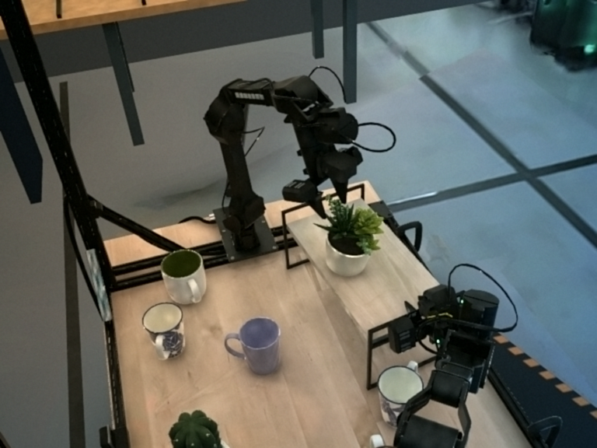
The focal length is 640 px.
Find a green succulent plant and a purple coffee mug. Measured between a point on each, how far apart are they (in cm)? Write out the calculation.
Green succulent plant: at (340, 253), depth: about 129.2 cm
Purple coffee mug: at (260, 358), depth: about 130.5 cm
Difference in the image plane: about 27.1 cm
Depth difference = 130.5 - 129.2 = 1.3 cm
Straight-line distance = sqrt(difference in the image plane^2 + depth difference^2) = sqrt(27.1^2 + 1.3^2) = 27.1 cm
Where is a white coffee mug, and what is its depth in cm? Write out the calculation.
Pixel: (188, 281)
Opposite edges: (178, 250), (189, 303)
Apparent size = sqrt((189 - 178)^2 + (303 - 250)^2) = 54 px
Real size: about 12.7 cm
Distance = focal length * real size / apparent size = 640 * 12.7 / 54 = 150.5 cm
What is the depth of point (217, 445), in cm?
97.4
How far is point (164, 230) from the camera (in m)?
1.727
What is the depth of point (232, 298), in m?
1.527
